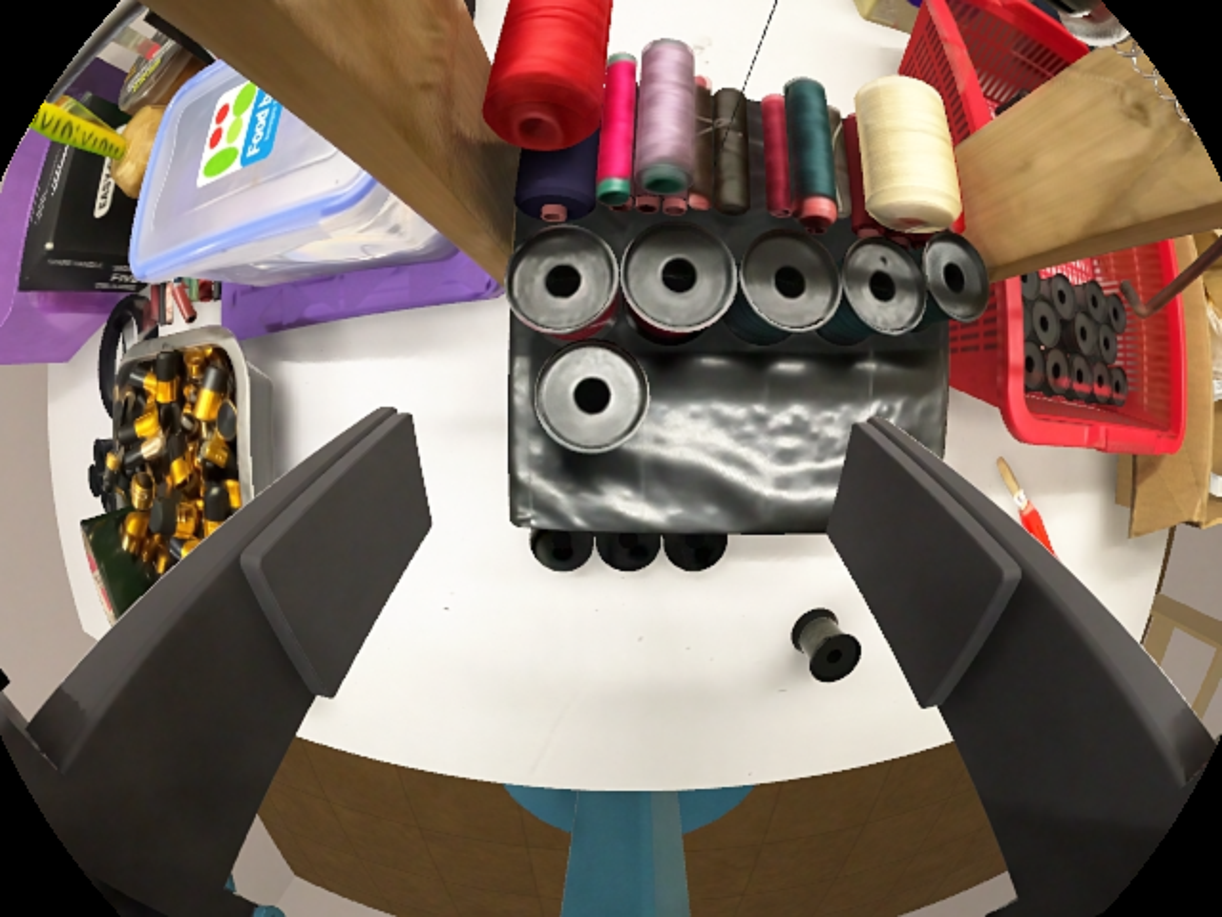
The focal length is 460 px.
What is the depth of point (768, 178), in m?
0.136
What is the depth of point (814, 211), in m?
0.122
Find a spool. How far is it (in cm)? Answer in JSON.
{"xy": [598, 392], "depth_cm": 15.3}
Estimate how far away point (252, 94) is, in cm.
11.3
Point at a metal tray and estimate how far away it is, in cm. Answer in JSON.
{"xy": [254, 383], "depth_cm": 20.9}
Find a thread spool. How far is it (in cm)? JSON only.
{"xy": [734, 172], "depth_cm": 13.1}
